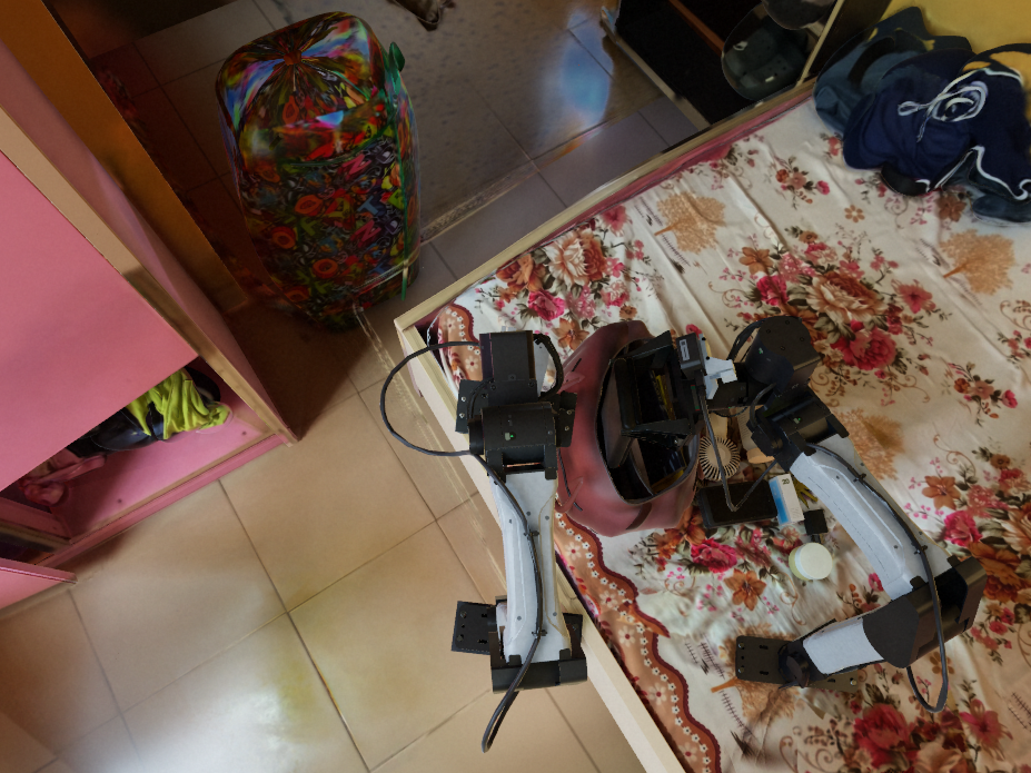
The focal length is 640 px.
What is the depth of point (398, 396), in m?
1.602
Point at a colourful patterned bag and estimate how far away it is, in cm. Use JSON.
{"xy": [339, 118], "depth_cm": 111.5}
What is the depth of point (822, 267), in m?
1.312
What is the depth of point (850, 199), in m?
1.360
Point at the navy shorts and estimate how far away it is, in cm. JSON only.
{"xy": [1000, 150], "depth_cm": 126.4}
